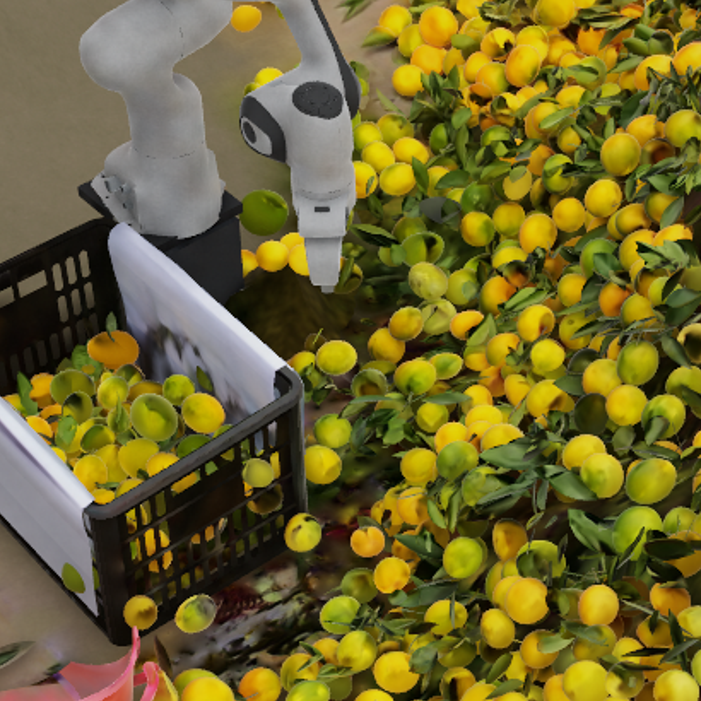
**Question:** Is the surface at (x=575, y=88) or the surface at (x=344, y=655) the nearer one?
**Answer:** the surface at (x=344, y=655)

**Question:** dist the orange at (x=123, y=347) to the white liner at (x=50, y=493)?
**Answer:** around 0.43 m

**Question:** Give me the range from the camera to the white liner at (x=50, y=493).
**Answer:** around 2.96 m

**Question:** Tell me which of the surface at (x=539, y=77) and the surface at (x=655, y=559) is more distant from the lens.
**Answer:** the surface at (x=539, y=77)

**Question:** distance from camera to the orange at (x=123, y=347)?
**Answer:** around 3.35 m

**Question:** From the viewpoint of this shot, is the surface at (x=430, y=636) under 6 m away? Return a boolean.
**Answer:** true

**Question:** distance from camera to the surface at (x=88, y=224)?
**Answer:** around 3.30 m

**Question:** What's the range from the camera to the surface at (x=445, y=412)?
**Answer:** around 3.22 m

